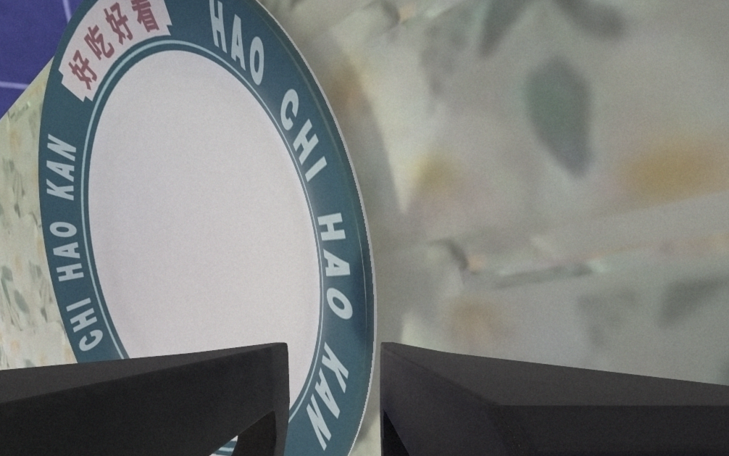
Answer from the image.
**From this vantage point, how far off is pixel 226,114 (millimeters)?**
Maybe 162 millimetres.

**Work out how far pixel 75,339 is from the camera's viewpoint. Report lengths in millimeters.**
228 millimetres or so.

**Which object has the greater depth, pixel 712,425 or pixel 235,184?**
Farther: pixel 235,184

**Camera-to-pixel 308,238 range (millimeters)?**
That's 146 millimetres.

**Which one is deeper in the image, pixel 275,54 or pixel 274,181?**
That would be pixel 274,181.

